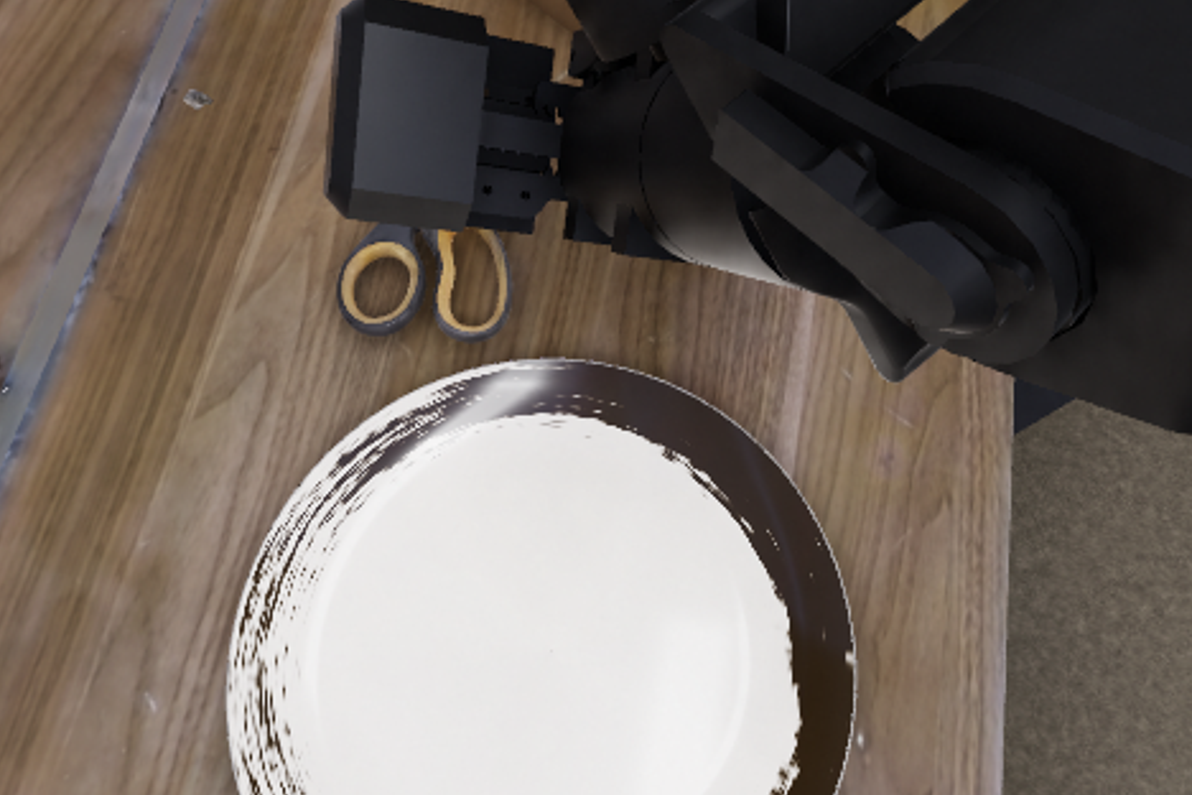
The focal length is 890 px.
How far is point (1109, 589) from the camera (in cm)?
131.3
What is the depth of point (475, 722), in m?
0.374
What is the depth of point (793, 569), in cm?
40.2
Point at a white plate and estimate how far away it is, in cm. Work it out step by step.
Location: (490, 724)
Edge pixels: (226, 689), (855, 689)
Apparent span = 855 - 226 = 629 px
Physical span ≈ 26.1 cm
Distance from the camera = focal length * physical span / apparent span = 890 * 26.1 / 629 = 36.9 cm
